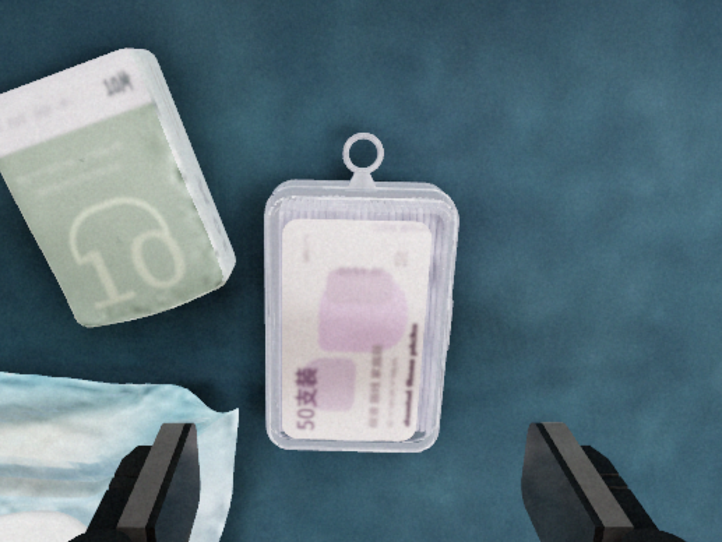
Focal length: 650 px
> How far does the camera sit from the surface at [173, 44]? Roughly is fine. Don't use digits.
Eight inches
> What's the depth to the green small box at pixel [120, 154]? Roughly is fine. Don't use digits.
Seven inches
> how about the surface at [686, 303], is it farther than 19 inches from the camera
No
> What is the distance between the camera and the surface at [321, 10]? Roughly is fine. Don't use digits.
Eight inches
> What's the distance from my viewpoint to the clear floss pick box at pixel [391, 282]? Roughly is fine. Don't use digits.
Eight inches
> Quick one: depth of the surface at [379, 324]? Roughly is fine. Don't use digits.
Eight inches
> the depth at the surface at [634, 143]? Roughly is fine. Don't use digits.
Eight inches
